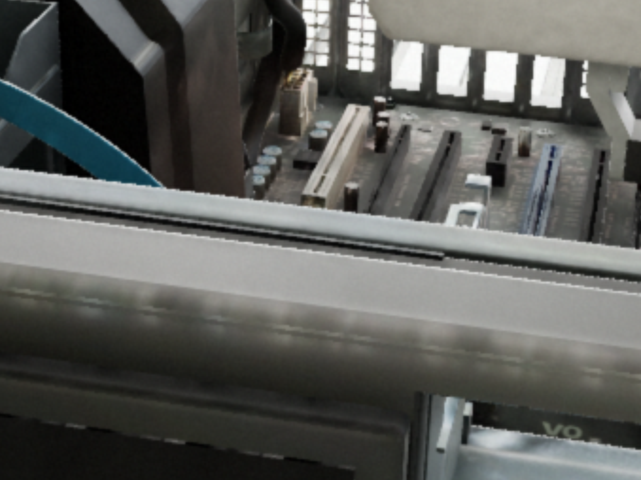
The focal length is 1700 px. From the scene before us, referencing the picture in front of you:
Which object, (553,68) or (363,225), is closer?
(363,225)

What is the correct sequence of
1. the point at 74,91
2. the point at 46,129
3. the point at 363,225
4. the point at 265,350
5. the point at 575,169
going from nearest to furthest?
the point at 265,350 → the point at 363,225 → the point at 46,129 → the point at 74,91 → the point at 575,169

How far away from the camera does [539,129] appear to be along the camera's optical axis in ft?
2.35

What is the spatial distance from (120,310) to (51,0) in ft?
0.65

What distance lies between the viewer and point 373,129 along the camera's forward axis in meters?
0.71

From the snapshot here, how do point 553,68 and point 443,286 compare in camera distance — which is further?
point 553,68

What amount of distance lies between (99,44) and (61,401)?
0.605 ft

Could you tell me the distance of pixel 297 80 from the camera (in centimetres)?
70.4

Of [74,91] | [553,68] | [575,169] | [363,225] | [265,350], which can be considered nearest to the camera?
[265,350]

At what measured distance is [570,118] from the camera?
72.3cm

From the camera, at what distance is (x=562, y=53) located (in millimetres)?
554

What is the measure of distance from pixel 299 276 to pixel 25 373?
2.01 inches

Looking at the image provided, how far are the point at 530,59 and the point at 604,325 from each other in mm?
437

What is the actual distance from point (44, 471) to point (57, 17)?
0.18 m

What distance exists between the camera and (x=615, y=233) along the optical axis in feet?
2.09

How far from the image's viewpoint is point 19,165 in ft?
1.59

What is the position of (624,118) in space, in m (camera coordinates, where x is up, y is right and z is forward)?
(0.041, 0.103, 0.573)

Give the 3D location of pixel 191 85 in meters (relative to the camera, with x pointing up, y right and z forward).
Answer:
(0.046, -0.038, 0.502)

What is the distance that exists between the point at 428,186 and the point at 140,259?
0.35 metres

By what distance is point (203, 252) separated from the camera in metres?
0.31

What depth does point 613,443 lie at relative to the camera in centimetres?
51.8

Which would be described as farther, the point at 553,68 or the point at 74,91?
the point at 553,68

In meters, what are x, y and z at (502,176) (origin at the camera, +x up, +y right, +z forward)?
(0.025, 0.071, 0.666)
